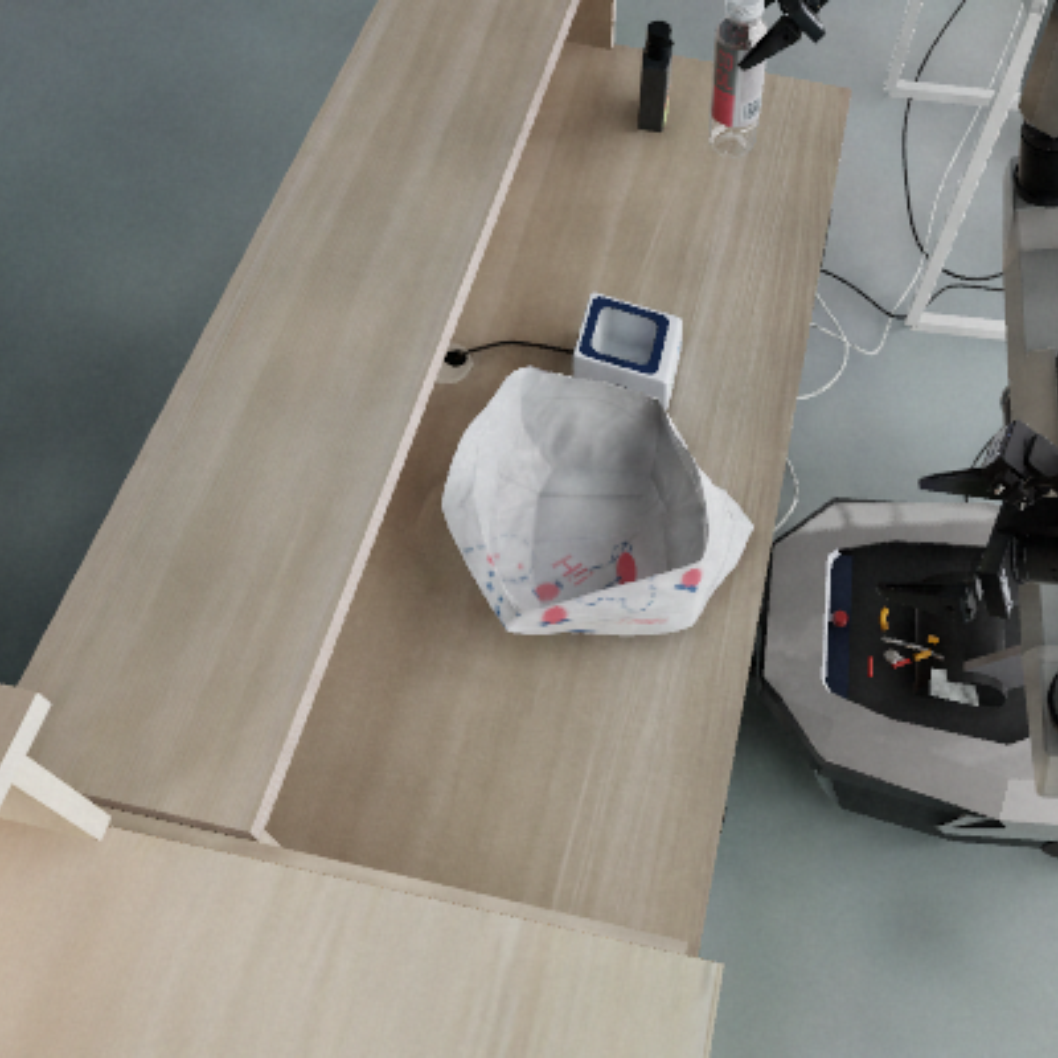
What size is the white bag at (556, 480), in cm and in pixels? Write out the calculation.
Real span ≈ 30.9 cm
Endpoints: (492, 396), (671, 631)
Apparent span = √((671 − 492)² + (631 − 396)²) = 295 px
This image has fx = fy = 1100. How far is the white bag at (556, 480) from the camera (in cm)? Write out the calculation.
Depth = focal length × real span / apparent span = 1100 × 30.9 / 295 = 115.2 cm
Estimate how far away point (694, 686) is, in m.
1.091
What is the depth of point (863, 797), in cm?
168.7
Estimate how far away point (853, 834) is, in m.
1.773
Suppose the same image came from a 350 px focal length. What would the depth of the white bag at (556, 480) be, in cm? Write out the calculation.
Depth = focal length × real span / apparent span = 350 × 30.9 / 295 = 36.7 cm
